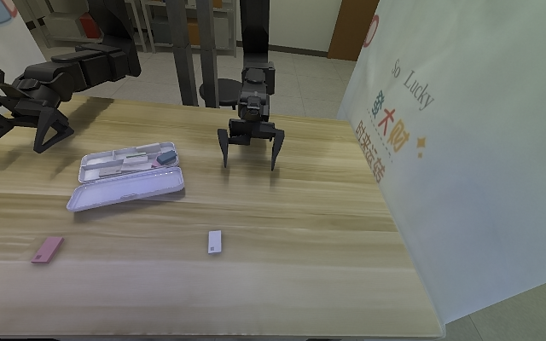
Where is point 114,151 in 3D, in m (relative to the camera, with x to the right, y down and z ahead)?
(-0.383, -0.046, 0.550)

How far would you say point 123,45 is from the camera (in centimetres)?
73.6

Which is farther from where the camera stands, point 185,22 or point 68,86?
point 185,22

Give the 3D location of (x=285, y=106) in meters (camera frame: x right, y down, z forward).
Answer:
(0.126, -0.656, 2.314)

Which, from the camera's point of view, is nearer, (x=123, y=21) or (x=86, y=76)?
(x=86, y=76)

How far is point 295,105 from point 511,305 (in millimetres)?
2064

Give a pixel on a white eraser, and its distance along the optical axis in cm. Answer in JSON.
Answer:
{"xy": [104, 170], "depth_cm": 50.9}

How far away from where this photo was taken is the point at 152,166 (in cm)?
53.4

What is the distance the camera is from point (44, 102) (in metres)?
0.454

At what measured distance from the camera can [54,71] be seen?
0.491 m

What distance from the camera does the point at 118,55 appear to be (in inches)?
26.97

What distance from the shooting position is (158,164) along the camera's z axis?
0.539 meters

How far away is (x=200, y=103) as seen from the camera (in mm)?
2155

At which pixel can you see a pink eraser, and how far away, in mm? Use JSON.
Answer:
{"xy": [49, 245], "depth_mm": 389}

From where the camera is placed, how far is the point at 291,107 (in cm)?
230.4

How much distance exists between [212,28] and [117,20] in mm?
278

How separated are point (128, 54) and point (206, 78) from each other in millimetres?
254

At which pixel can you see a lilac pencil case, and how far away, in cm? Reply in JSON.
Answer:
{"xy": [107, 193], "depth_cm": 46.3}

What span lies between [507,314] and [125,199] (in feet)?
5.692

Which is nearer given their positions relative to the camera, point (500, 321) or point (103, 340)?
point (103, 340)
